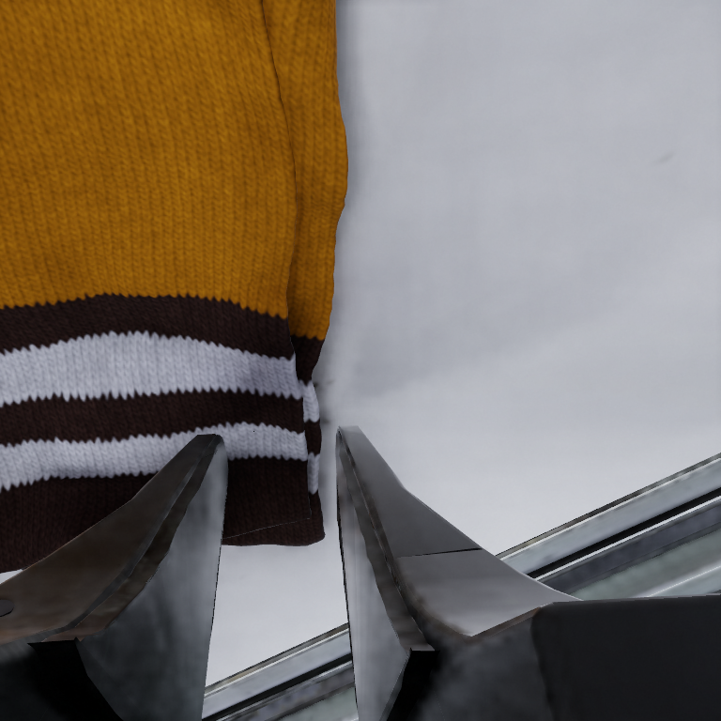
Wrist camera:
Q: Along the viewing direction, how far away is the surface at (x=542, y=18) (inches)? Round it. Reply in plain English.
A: Depth: 5 inches.
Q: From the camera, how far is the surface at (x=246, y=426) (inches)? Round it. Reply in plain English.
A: Around 6 inches.
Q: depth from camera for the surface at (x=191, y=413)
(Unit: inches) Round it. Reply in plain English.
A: That's 6 inches.
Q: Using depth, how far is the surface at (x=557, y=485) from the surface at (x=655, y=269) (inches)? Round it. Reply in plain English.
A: That's roughly 2 inches.
